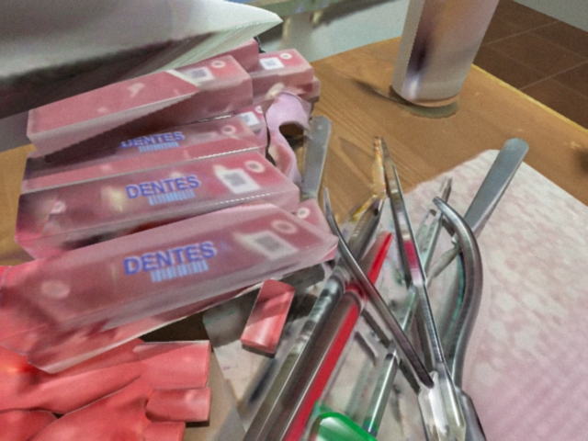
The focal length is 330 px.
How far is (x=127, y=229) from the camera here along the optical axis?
11.7 cm

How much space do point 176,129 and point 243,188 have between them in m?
0.047

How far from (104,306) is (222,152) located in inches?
2.84

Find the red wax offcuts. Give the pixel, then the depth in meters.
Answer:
(163,367), 0.115 meters

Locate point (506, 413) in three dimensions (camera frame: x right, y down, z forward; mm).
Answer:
(77, 70, 119)

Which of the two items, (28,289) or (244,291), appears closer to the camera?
(28,289)

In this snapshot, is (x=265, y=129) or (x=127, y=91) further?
(x=265, y=129)

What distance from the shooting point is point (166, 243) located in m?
0.109

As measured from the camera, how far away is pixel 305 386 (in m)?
0.113

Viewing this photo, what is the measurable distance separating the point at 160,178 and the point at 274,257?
56 millimetres

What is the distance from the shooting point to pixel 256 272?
0.110 metres

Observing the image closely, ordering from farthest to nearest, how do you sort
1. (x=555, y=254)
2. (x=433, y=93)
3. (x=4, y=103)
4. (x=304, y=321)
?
(x=433, y=93) → (x=555, y=254) → (x=304, y=321) → (x=4, y=103)

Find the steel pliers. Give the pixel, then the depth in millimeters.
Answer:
(435, 418), 109 millimeters

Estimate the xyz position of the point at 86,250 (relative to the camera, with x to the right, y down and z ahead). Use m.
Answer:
(-0.066, 0.010, 0.106)

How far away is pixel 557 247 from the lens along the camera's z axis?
16.6cm

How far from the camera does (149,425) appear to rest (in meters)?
0.107

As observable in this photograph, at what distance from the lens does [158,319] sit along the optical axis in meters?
0.114

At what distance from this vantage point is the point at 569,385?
0.414 ft

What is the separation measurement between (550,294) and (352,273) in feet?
0.308

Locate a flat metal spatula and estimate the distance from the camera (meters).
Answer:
[506,160], 0.202 meters
